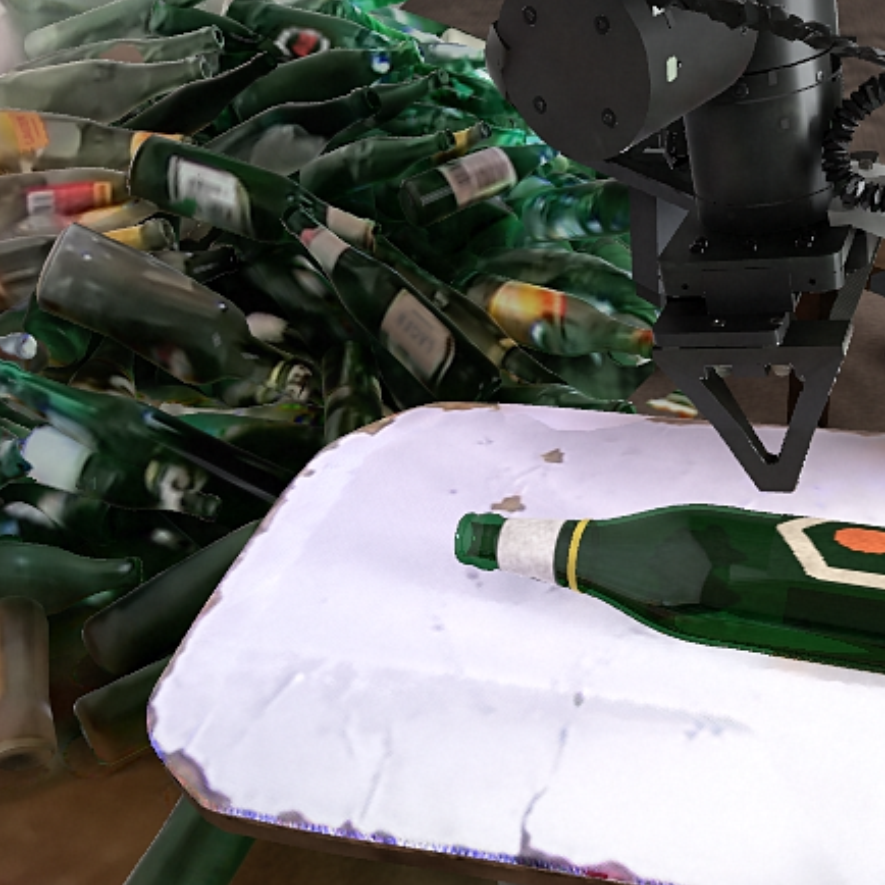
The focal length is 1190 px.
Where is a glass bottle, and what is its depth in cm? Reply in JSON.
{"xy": [168, 308], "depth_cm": 108.5}
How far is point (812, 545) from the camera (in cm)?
52.4
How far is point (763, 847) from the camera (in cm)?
47.1
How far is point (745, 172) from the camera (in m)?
0.413
